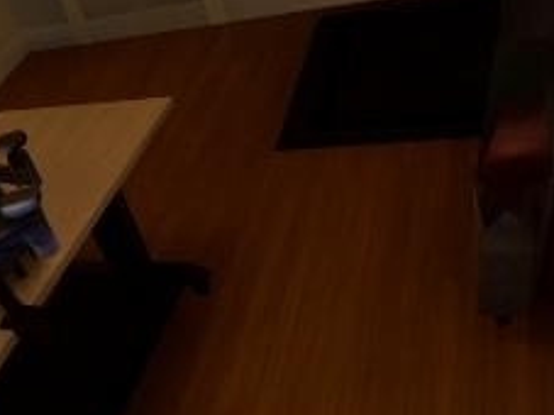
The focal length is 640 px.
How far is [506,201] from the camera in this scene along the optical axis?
1.556 m

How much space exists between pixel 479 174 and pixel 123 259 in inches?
43.54

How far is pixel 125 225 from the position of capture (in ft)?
6.422

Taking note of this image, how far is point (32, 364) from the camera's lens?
1.734m

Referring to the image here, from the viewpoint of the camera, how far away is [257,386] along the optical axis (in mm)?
1817

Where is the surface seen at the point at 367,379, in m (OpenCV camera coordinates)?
(0.232, 0.478, 1.783)

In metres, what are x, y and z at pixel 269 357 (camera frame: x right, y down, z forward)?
(-0.034, 0.452, 1.893)

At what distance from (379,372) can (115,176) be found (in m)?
0.898

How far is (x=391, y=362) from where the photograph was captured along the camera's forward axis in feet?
5.955

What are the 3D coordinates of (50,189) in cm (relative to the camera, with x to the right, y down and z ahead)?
(-56.2, -4.3, 150.4)

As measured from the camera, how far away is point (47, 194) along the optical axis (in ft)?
4.884

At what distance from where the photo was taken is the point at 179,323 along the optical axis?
206.1 cm

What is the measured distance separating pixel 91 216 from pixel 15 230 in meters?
0.797

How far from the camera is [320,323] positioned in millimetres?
1965

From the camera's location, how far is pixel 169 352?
1.969 m
